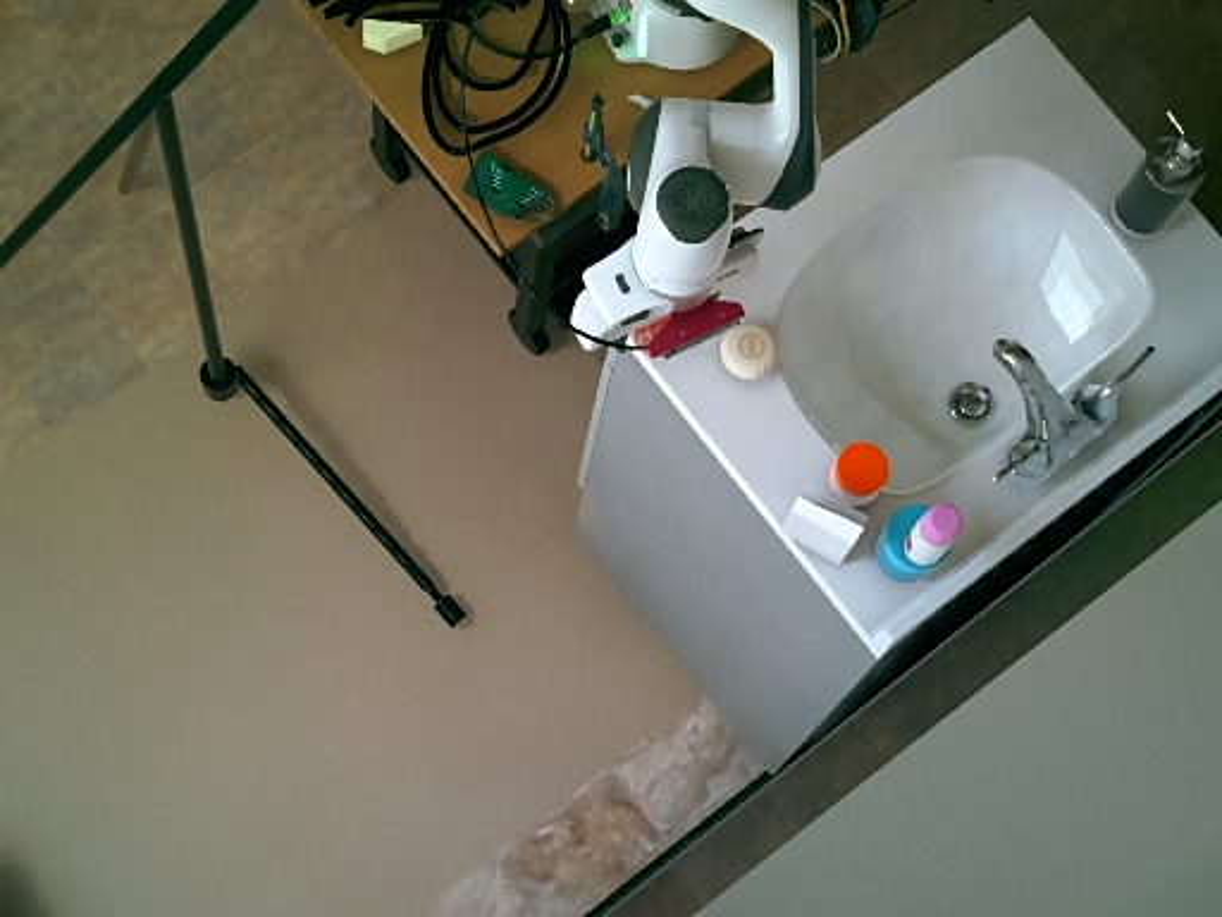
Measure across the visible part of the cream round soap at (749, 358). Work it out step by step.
Real span ≈ 6.2 cm
Edges: (749, 322), (749, 379)
Span in the image = 379 - 322 = 57 px
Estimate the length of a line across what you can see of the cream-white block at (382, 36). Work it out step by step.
Real span ≈ 6.0 cm
Edges: (363, 35), (414, 40)
Span in the image = √((414 - 363)² + (40 - 35)²) = 51 px
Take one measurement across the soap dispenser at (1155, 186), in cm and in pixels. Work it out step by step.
Real span ≈ 6.3 cm
Edges: (1133, 170), (1181, 206)
Span in the image = √((1181 - 1133)² + (206 - 170)²) = 60 px
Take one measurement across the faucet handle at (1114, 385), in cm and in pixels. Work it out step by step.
Real span ≈ 9.9 cm
Edges: (1085, 415), (1152, 348)
Span in the image = √((1152 - 1085)² + (415 - 348)²) = 95 px
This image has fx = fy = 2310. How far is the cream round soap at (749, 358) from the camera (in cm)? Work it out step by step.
Distance = focal length × real span / span in the image = 2310 × 6.2 / 57 = 251.3 cm
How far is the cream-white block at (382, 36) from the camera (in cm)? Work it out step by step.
Distance = focal length × real span / span in the image = 2310 × 6.0 / 51 = 271.8 cm
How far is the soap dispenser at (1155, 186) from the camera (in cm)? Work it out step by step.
Distance = focal length × real span / span in the image = 2310 × 6.3 / 60 = 242.6 cm
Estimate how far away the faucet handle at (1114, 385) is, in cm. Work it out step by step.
Distance = focal length × real span / span in the image = 2310 × 9.9 / 95 = 240.7 cm
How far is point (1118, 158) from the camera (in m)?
2.59
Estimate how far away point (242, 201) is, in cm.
342.9
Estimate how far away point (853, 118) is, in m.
3.54
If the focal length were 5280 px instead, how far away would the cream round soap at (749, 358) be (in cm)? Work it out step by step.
Distance = focal length × real span / span in the image = 5280 × 6.2 / 57 = 574.3 cm
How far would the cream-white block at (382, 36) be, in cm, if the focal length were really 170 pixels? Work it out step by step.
Distance = focal length × real span / span in the image = 170 × 6.0 / 51 = 20.0 cm
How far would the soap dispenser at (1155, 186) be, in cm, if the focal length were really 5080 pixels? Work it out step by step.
Distance = focal length × real span / span in the image = 5080 × 6.3 / 60 = 533.4 cm
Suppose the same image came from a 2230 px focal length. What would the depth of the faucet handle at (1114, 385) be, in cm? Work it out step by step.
Distance = focal length × real span / span in the image = 2230 × 9.9 / 95 = 232.4 cm
